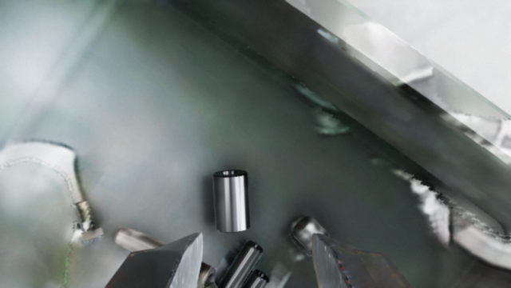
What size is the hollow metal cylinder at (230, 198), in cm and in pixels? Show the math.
Real span ≈ 2.8 cm
Opposite edges: (229, 169), (233, 232)
Apparent span = √((233 - 229)² + (232 - 169)²) = 63 px
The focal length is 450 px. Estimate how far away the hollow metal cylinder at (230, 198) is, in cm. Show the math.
Distance from the camera = focal length × real span / apparent span = 450 × 2.8 / 63 = 20.0 cm
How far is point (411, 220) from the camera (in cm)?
21.1
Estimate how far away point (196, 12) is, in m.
0.195
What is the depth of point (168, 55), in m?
0.201
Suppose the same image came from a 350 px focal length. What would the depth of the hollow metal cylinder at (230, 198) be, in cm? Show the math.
Distance from the camera = focal length × real span / apparent span = 350 × 2.8 / 63 = 15.6 cm
